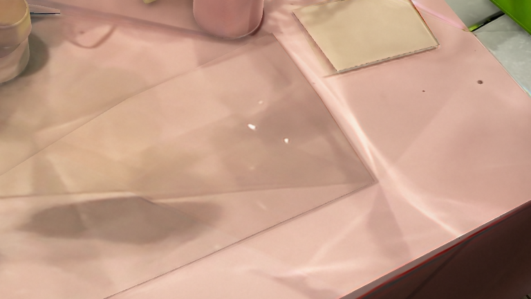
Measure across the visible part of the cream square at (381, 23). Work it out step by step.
Physical size ≈ 11.7 cm
Endpoints: (313, 41), (420, 14)
Size in the image = √((420 - 313)² + (41 - 14)²) = 110 px
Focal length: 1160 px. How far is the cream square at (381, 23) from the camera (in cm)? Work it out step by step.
Depth = focal length · physical size / size in the image = 1160 · 11.7 / 110 = 123.4 cm
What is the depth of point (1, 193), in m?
1.029
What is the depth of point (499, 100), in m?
1.130
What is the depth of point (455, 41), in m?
1.170
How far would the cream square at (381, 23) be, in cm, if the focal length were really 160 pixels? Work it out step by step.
Depth = focal length · physical size / size in the image = 160 · 11.7 / 110 = 17.0 cm
